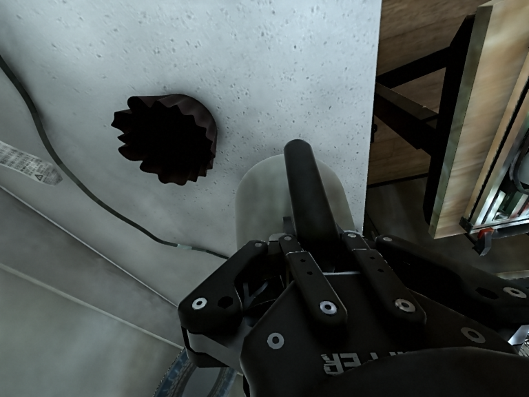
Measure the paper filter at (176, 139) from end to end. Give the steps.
True span ≈ 11.1 cm
Opposite edges: (119, 139), (216, 139)
Span in the image = 216 − 119 = 97 px
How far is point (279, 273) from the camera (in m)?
0.118
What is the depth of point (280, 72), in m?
0.236
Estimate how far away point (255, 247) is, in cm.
11.1
